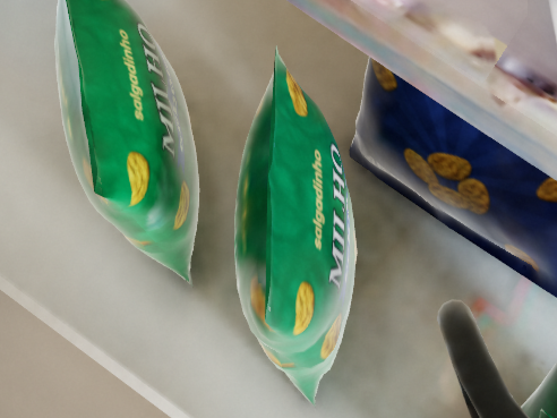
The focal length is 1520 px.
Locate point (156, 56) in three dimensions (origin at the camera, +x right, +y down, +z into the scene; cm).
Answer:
(-7.0, -8.8, 87.3)

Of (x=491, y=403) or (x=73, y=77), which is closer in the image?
(x=491, y=403)

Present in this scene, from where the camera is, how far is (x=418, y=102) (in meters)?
0.89

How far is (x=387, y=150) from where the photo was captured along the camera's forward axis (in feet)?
3.07

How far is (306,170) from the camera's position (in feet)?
2.64

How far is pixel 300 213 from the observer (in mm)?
789

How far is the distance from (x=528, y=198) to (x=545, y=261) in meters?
0.06

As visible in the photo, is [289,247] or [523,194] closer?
[289,247]

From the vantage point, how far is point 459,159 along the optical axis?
89.4cm

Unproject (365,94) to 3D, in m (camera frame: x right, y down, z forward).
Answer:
(0.053, -0.070, 0.932)

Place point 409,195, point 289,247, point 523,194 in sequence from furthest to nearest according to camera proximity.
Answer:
point 409,195 → point 523,194 → point 289,247

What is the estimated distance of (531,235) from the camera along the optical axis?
0.91 m

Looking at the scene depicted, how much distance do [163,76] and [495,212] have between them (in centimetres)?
21.3

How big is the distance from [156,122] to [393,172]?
190 millimetres

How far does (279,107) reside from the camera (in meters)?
0.81

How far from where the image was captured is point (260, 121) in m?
0.82

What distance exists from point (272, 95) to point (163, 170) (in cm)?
7.3
